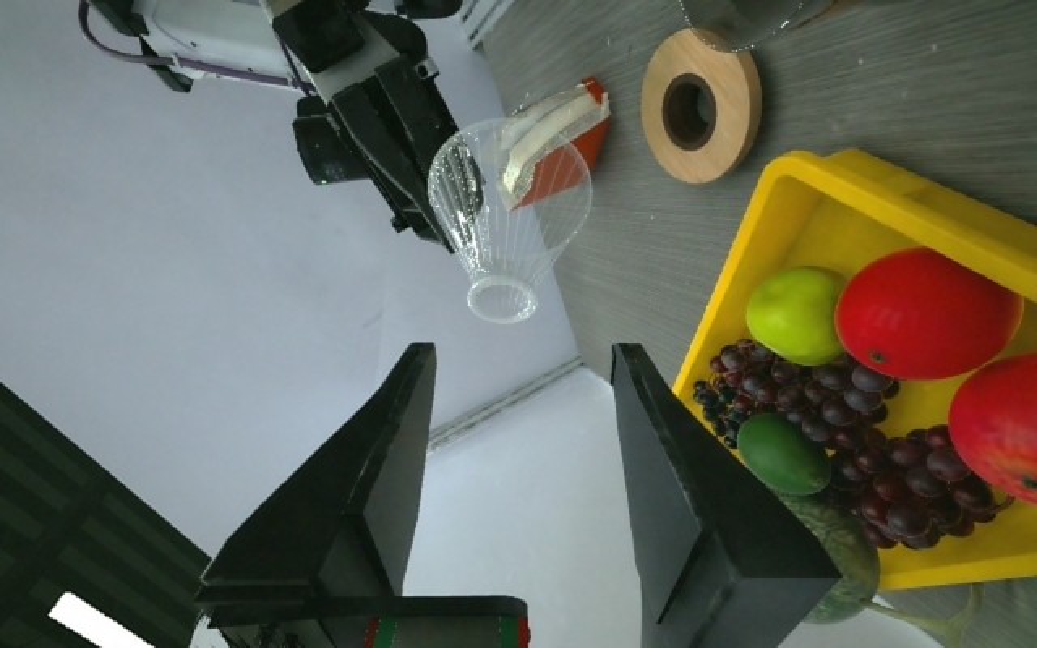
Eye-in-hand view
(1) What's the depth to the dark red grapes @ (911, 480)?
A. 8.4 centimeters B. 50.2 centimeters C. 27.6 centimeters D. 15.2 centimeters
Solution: C. 27.6 centimeters
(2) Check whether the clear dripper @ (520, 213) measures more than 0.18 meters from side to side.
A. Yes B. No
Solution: B. No
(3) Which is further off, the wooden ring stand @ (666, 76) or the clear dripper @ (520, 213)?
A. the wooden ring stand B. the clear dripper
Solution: A. the wooden ring stand
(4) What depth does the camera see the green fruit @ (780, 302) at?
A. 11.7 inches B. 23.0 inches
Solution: A. 11.7 inches
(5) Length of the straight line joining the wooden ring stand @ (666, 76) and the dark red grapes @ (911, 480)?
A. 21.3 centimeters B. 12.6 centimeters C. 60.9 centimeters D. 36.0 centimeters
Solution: D. 36.0 centimeters
